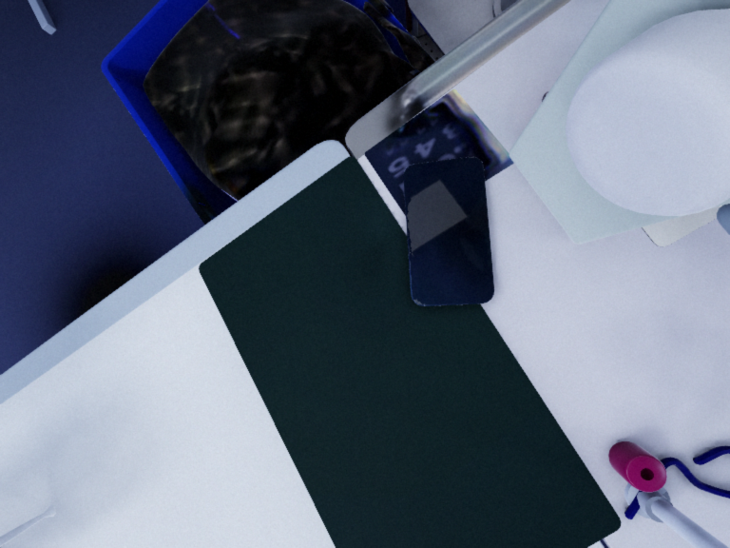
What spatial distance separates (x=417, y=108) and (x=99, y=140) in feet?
5.800

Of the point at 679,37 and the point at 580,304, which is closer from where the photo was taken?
the point at 679,37

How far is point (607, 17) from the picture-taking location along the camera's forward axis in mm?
132

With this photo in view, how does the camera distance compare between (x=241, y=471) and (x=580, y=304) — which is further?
(x=241, y=471)

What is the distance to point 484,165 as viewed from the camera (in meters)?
0.303

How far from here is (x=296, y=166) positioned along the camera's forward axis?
34.3 cm

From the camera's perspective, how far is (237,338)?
344mm

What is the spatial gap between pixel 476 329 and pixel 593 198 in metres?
0.151

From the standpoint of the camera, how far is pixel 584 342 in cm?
27.8

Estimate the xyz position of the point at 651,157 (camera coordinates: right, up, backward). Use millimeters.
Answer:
(114, 46, -113)

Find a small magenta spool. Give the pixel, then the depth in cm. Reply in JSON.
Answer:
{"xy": [633, 466], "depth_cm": 24.5}

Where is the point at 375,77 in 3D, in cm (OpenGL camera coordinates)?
(2.2, 40.0, -58.2)

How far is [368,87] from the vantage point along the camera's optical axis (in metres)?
0.580

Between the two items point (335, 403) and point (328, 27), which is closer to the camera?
point (335, 403)

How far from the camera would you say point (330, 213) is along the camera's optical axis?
0.330m

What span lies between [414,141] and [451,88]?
0.225 ft

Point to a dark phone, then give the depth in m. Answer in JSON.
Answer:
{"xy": [466, 269], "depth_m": 0.293}

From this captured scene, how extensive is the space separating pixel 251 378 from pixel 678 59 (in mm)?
393

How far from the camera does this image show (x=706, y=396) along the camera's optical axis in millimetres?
258

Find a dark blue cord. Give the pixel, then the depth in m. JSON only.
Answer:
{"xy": [678, 462], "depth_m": 0.253}
